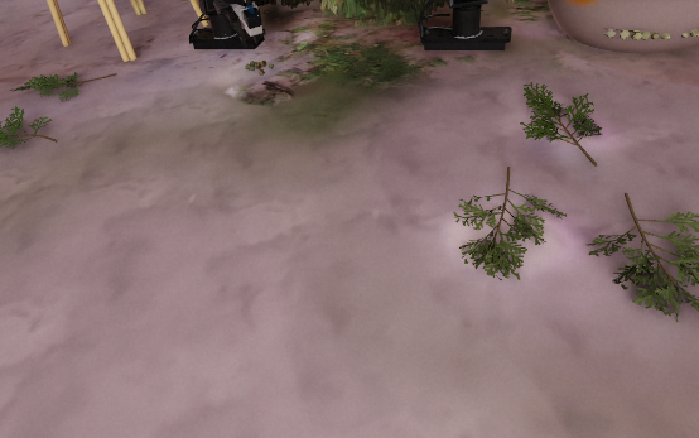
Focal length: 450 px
(1) From the camera, how far is the leafy sprig at column 634, row 268? Reply in plain English.
Solution: 0.492 metres or so.
(2) Which one is more in the foreground, the point at column 130, row 335 or the chair at column 120, row 39? Reply in plain English.
Solution: The point at column 130, row 335, I think.
(3) Please determine how far apart the chair at column 120, row 39 and the point at column 80, row 67 are. Reply in plain English.
Solution: I'd say 0.143 metres.
